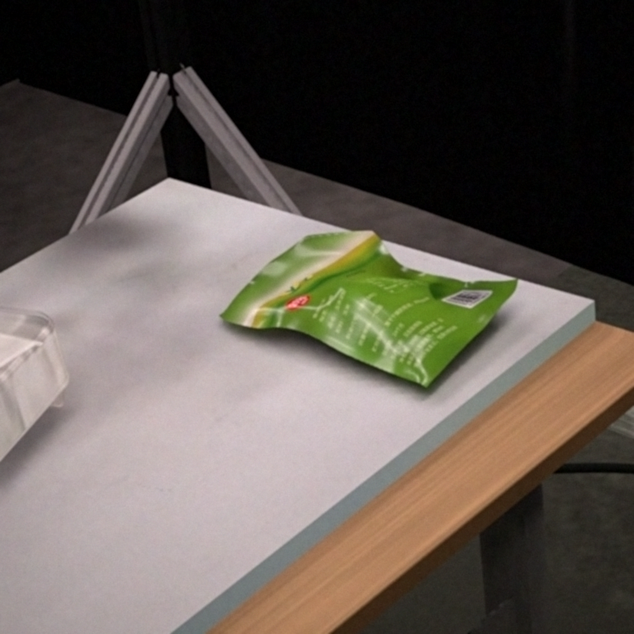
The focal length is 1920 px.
the spot at pixel 450,194/the green plastic food bag at 404,327 farther from lens	the spot at pixel 450,194
farther of the spot at pixel 548,405 and the spot at pixel 615,626	the spot at pixel 615,626
the spot at pixel 323,360 camera range	1.54 metres
